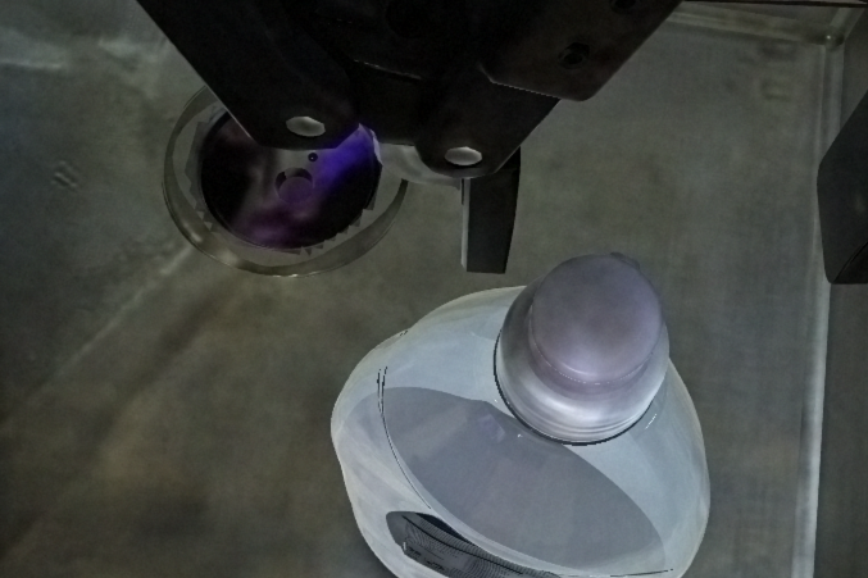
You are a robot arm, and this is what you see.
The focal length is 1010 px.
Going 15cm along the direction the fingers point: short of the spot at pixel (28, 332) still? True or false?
True.
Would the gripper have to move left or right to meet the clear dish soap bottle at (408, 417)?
The clear dish soap bottle at (408, 417) is positioned to the gripper's left.
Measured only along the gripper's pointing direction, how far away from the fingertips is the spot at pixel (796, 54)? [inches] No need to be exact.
For the fingertips to be even with the spot at pixel (796, 54), the arm must advance 11in.
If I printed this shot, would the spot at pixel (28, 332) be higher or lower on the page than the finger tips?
In the shot, the spot at pixel (28, 332) appears lower than the finger tips.
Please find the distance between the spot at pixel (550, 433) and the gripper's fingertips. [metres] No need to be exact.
The distance from the fingertips to the spot at pixel (550, 433) is 0.04m.
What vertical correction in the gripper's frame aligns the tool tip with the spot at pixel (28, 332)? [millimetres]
For the arm to point straight at the spot at pixel (28, 332), its up/down shift in the gripper frame is 76mm up.
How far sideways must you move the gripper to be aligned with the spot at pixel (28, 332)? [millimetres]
Compared with the fingertips, the spot at pixel (28, 332) sits off to the side by 227mm to the left.
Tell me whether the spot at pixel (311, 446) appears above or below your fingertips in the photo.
The spot at pixel (311, 446) appears below the fingertips in the photo.
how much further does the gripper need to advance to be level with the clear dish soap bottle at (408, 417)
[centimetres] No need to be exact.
In the gripper's forward direction, the gap from the tips to the clear dish soap bottle at (408, 417) measures 6cm.
